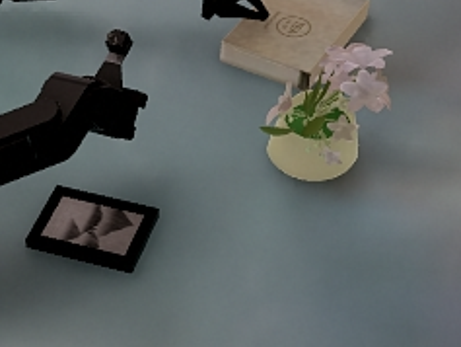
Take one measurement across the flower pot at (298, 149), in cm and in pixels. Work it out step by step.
Real span ≈ 21.2 cm
Opposite edges: (286, 173), (370, 47)
Span in the image = √((370 - 286)² + (173 - 47)²) = 151 px
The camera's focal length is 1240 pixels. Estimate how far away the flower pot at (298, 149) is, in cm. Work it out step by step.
Distance from the camera = focal length × real span / span in the image = 1240 × 21.2 / 151 = 174.1 cm
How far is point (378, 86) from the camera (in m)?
1.650
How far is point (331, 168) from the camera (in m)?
1.733
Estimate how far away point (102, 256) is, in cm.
162.7
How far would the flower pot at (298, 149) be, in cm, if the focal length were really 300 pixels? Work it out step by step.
Distance from the camera = focal length × real span / span in the image = 300 × 21.2 / 151 = 42.1 cm
